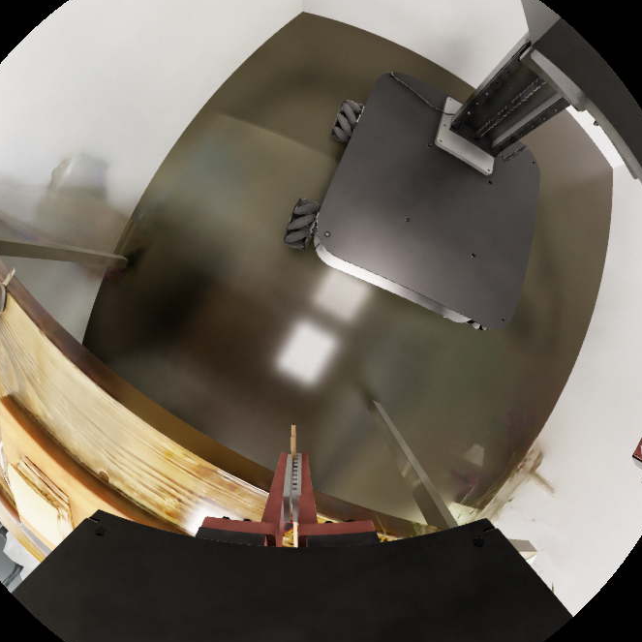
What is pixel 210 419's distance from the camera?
89.1 cm

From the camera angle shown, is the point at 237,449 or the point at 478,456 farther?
the point at 478,456

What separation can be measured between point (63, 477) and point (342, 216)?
24.29 inches

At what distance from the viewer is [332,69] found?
785 mm

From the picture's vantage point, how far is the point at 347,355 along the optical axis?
895 millimetres

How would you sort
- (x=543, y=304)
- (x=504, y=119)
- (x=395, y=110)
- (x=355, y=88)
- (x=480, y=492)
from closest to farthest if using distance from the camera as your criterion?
(x=504, y=119), (x=395, y=110), (x=355, y=88), (x=543, y=304), (x=480, y=492)

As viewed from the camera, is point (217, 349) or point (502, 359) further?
point (502, 359)

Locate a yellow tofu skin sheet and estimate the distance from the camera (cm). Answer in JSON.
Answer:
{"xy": [53, 508], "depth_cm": 12.7}

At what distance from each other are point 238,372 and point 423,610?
35.51 inches

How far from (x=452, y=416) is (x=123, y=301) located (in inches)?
52.12

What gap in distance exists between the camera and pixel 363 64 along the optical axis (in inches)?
31.00

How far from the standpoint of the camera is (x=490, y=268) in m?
0.58

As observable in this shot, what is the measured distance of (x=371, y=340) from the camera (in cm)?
89.4

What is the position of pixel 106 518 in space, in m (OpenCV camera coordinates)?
(-0.071, 0.067, 0.055)

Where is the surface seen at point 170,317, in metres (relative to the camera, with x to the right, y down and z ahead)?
(-0.515, -0.014, 0.849)

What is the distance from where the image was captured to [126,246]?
2.664ft

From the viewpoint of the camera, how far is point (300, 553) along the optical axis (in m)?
0.06

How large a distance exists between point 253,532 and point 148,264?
3.259ft
